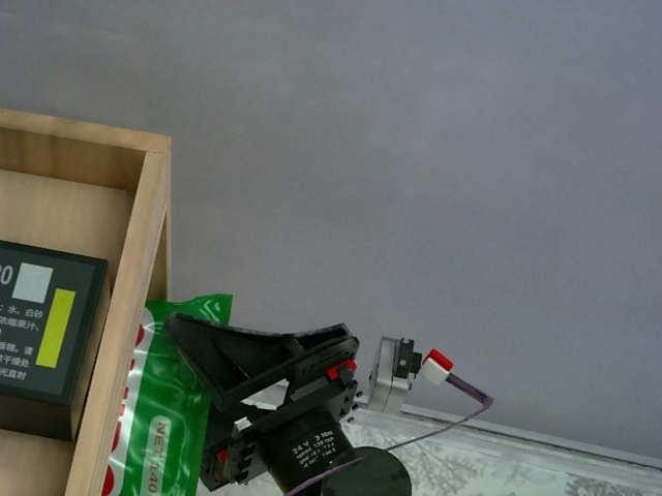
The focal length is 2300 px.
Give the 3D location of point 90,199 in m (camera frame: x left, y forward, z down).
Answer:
(0.153, 1.462, -0.031)

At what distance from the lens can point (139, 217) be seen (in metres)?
1.399

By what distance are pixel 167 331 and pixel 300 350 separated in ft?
0.301

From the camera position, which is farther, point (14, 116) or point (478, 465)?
point (478, 465)

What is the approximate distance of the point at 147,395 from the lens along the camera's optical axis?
154.8cm

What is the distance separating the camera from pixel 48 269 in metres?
1.377

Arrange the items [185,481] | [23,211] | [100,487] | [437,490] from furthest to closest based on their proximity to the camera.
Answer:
1. [437,490]
2. [185,481]
3. [23,211]
4. [100,487]

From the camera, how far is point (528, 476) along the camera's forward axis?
185.8 centimetres

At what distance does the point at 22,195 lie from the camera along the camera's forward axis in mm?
1461

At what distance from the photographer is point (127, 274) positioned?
4.521 feet

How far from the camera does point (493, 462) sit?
186.3 centimetres

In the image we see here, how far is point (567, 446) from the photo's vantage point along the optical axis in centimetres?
189.2

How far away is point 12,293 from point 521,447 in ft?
2.133

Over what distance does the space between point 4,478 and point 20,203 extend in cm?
19.2

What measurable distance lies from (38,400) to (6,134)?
0.191 m

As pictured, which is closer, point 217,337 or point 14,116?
point 14,116

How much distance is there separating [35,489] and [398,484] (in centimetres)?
23.6

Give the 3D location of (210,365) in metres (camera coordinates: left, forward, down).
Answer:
(0.080, 1.520, 0.078)

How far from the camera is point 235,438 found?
1531 millimetres

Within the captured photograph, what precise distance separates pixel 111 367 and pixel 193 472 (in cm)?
22.7

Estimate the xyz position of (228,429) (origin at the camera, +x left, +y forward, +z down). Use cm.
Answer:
(7.2, 160.7, 12.7)

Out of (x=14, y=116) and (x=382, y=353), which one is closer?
(x=14, y=116)

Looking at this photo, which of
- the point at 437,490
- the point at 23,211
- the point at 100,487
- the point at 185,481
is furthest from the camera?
the point at 437,490
